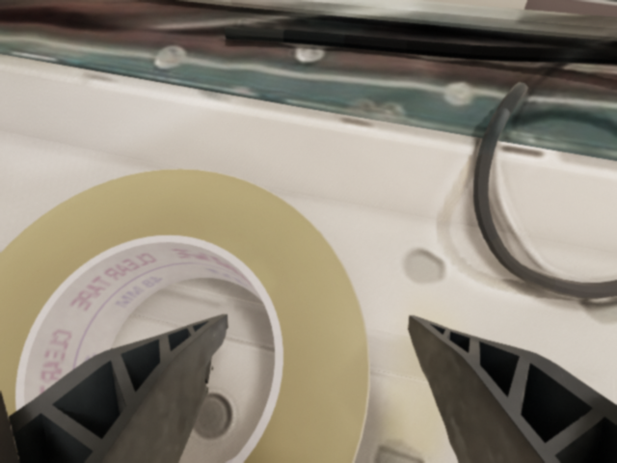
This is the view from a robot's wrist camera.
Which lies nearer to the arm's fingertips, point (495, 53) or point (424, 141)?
point (424, 141)
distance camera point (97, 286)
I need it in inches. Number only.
5.7
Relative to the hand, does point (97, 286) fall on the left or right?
left
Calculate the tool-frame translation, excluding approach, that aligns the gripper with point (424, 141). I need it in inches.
1.9 right, 1.9 up
